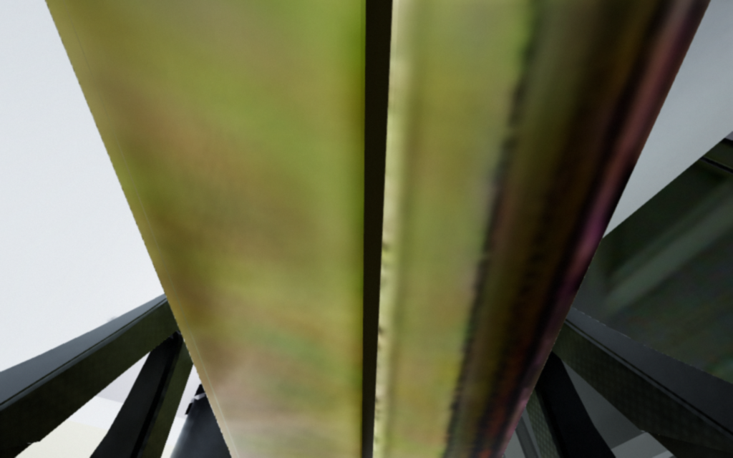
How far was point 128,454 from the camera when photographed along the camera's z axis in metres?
0.077

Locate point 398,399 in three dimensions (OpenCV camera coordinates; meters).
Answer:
(0.008, 0.041, 0.083)

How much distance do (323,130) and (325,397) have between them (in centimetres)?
6.5

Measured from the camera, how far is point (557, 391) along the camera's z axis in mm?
86

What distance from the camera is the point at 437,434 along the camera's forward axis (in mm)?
92

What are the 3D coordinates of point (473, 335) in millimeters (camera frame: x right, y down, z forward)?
(22, 22, 71)

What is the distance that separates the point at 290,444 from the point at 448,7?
0.107m

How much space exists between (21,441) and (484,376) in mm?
84

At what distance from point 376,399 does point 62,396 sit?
0.200ft

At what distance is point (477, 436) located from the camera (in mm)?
93

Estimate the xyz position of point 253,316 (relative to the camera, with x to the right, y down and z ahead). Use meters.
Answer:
(-0.023, 0.018, 0.069)

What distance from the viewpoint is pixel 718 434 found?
0.145ft

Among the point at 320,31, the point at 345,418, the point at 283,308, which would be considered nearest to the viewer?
the point at 320,31

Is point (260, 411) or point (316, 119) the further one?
point (260, 411)

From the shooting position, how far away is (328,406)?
0.086 meters

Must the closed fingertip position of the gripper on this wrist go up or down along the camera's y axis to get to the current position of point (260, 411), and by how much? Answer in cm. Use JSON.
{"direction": "down", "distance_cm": 2.4}

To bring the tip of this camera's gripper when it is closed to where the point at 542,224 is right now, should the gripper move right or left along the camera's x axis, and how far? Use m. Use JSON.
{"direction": "right", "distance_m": 0.034}

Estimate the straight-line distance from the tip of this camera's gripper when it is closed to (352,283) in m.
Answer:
0.039

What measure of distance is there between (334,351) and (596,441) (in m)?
0.064

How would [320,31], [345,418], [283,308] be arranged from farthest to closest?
[345,418]
[283,308]
[320,31]

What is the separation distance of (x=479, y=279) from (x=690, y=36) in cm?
4.3

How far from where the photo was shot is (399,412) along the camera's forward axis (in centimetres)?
8.6

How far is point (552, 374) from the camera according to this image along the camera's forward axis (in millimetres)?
88

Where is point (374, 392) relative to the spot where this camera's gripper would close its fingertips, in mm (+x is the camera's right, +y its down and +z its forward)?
(7, 19, -15)

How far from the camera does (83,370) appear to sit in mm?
63

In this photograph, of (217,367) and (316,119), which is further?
(217,367)

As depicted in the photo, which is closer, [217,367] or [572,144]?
[572,144]
